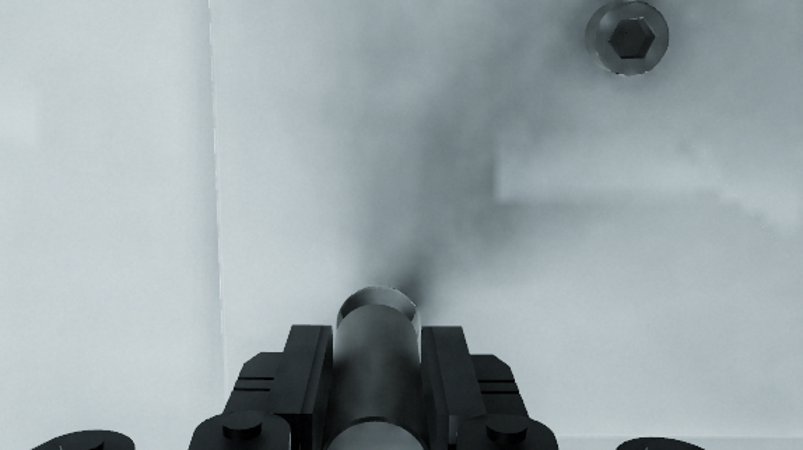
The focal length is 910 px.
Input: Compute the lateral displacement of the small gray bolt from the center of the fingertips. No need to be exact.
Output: Right by 4 centimeters
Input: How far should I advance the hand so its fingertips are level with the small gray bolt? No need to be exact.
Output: 2 centimeters
